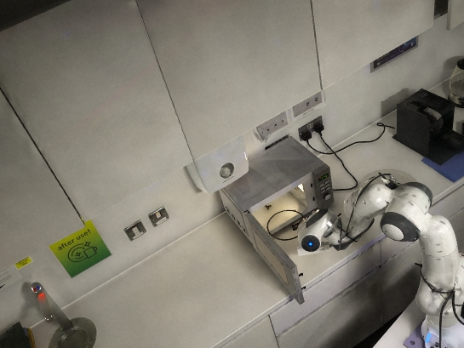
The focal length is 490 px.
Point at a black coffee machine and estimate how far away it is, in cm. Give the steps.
Position in the image: (417, 123)
Edges: (417, 152), (446, 99)
Size in the image = √((446 - 417)² + (152 - 99)²) = 60 px
Real size ≈ 29.1 cm
Distance = focal length × real size / size in the image = 490 × 29.1 / 60 = 237.7 cm
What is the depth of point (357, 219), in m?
1.698
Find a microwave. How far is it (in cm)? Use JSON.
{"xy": [267, 193], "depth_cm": 214.8}
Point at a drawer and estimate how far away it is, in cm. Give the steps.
Position in the image: (329, 282)
Edges: (272, 325), (380, 252)
Size in the image = √((380 - 272)² + (325 - 252)²) = 130 px
Real size ≈ 59.1 cm
Distance = focal length × real size / size in the image = 490 × 59.1 / 130 = 222.8 cm
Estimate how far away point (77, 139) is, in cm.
155.7
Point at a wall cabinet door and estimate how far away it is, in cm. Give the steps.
Position in the image: (84, 62)
Edges: (28, 131), (161, 72)
Size in the image = √((161 - 28)² + (131 - 72)²) = 145 px
Real size ≈ 44.5 cm
Distance = focal length × real size / size in the image = 490 × 44.5 / 145 = 150.4 cm
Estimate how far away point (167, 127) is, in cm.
170.0
